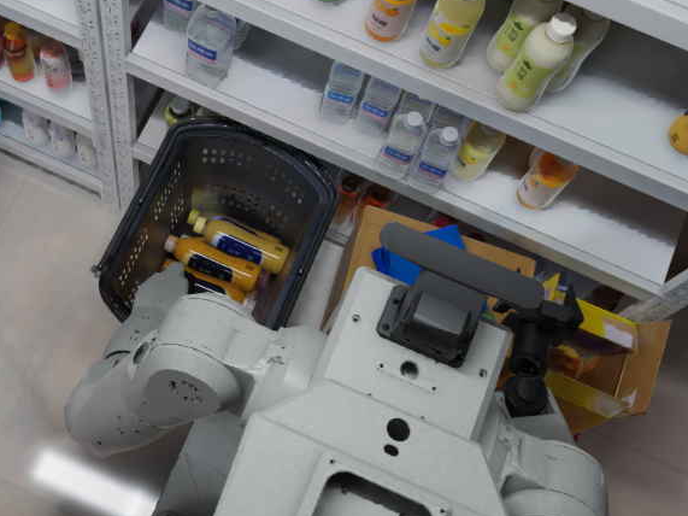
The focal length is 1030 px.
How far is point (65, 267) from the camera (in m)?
2.820
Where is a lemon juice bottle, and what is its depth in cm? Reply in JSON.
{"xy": [465, 12], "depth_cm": 148.7}
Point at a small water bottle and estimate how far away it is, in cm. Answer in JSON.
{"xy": [344, 83], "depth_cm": 185.4}
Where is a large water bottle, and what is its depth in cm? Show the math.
Position in the image: (201, 48)
Endpoints: (186, 41), (232, 48)
Apparent span = √((232 − 186)² + (48 − 41)²) = 47 px
Actual span ≈ 9.1 cm
Depth = focal length × actual span / apparent span = 1030 × 9.1 / 47 = 199.4 cm
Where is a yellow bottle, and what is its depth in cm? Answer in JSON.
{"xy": [216, 232], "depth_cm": 231.6}
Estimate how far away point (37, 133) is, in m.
2.724
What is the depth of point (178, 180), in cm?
224.1
